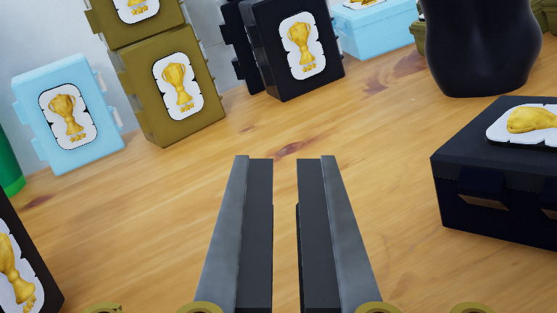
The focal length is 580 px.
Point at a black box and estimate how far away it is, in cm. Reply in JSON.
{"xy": [301, 40], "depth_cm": 65.8}
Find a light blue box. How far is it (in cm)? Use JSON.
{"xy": [85, 123], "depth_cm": 68.5}
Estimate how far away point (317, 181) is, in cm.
16.8
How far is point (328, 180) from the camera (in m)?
0.166
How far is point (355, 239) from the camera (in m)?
0.141
